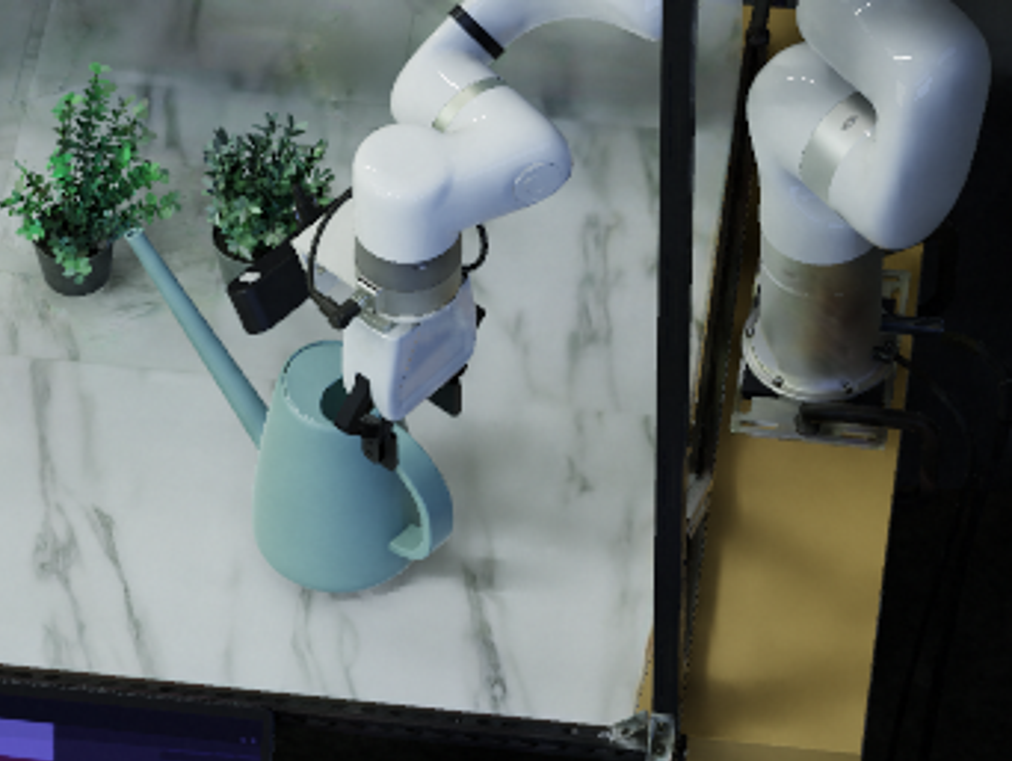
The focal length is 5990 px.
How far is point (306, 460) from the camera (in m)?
4.545
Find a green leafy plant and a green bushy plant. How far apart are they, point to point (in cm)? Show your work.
Green leafy plant: at (78, 250), depth ≈ 479.9 cm
Green bushy plant: at (270, 208), depth ≈ 477.5 cm
Difference in the image plane ≈ 15.7 cm
Depth difference = 479.9 - 477.5 = 2.4 cm
Total distance = √(difference in the image plane² + depth difference²) = √(15.7² + 2.4²) = 15.9 cm
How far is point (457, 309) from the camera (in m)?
4.384
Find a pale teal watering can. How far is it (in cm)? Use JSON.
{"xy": [380, 525], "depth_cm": 459.0}
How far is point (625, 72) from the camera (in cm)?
498.2
